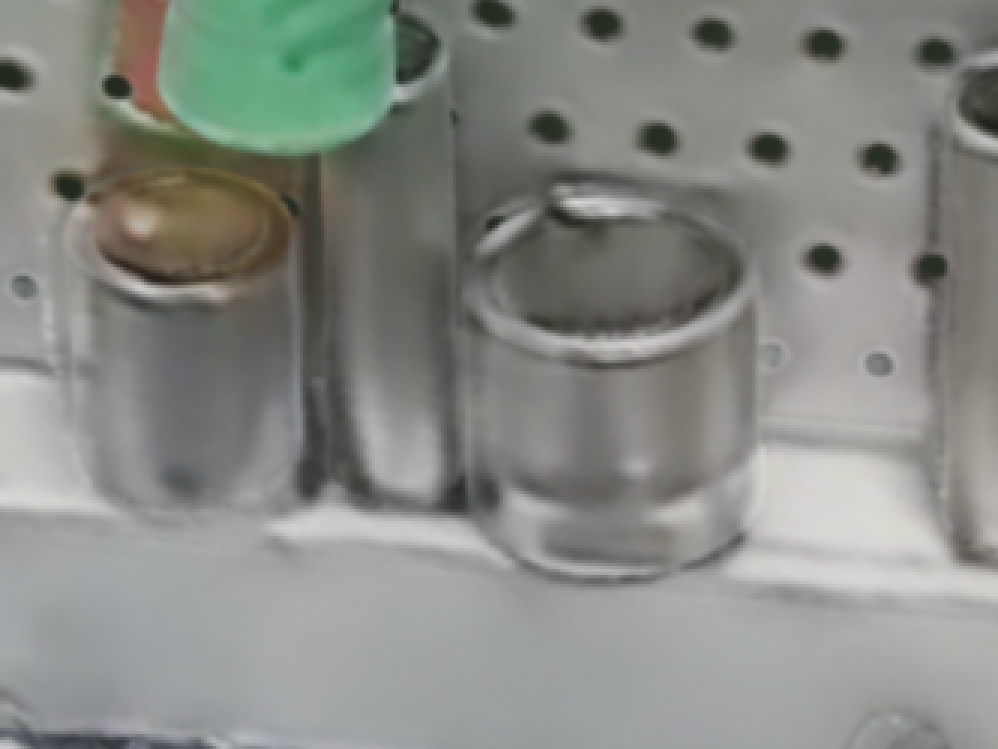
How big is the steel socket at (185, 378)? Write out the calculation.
Actual size ~ 4.7 cm
Edge pixels: (174, 168), (192, 508)
Apparent size = sqrt((192 - 174)**2 + (508 - 168)**2) = 340 px
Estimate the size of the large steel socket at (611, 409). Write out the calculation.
Actual size ~ 5.4 cm
Edge pixels: (611, 194), (611, 577)
Apparent size = 577 - 194 = 383 px
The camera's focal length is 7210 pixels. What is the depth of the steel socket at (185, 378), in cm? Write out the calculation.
Depth = focal length * actual size / apparent size = 7210 * 4.7 / 340 = 99.7 cm
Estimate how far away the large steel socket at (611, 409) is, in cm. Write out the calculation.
Depth = focal length * actual size / apparent size = 7210 * 5.4 / 383 = 101.7 cm
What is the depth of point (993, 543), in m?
0.993
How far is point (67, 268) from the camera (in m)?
0.990
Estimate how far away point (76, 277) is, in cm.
98.6
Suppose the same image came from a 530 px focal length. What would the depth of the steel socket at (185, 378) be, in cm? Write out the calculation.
Depth = focal length * actual size / apparent size = 530 * 4.7 / 340 = 7.3 cm
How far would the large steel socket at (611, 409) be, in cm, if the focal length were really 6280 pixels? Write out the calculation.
Depth = focal length * actual size / apparent size = 6280 * 5.4 / 383 = 88.5 cm
